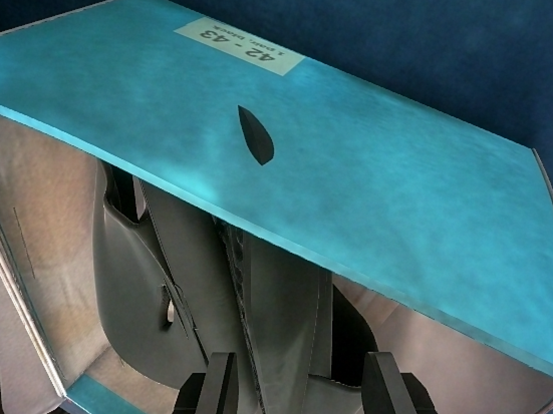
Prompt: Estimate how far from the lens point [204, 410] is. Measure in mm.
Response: 80 millimetres

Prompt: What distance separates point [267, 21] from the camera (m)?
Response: 0.148 metres

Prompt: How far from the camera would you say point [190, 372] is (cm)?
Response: 17.3 centimetres

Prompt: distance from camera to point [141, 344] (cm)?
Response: 17.1 centimetres

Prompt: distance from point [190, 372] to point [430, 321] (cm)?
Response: 12.4 centimetres

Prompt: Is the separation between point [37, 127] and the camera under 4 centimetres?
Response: No

